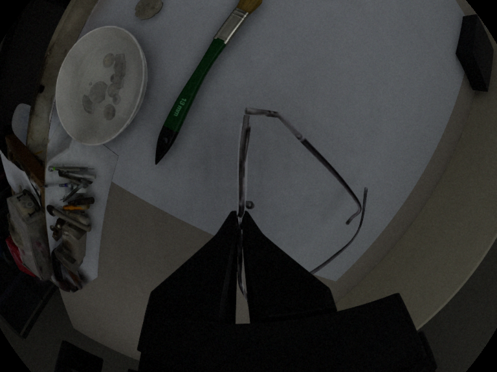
Query: Say how far the tool tip is from the white dish @ (110,54).
Result: Around 6.9 inches
Query: Going 2 inches along the direction the fingers point: short of the green-handled brush @ (214,50) still? Reply YES or NO.
Result: YES
